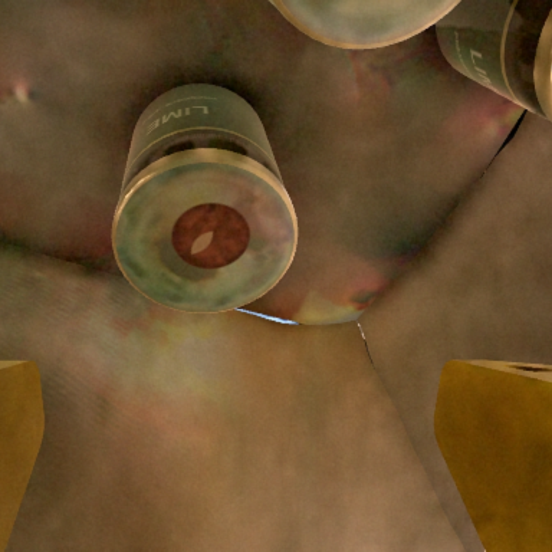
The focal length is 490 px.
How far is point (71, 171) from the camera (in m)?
0.182
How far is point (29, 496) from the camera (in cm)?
13.6
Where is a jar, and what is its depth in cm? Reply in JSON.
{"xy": [219, 232], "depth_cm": 12.7}
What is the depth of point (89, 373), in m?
0.173
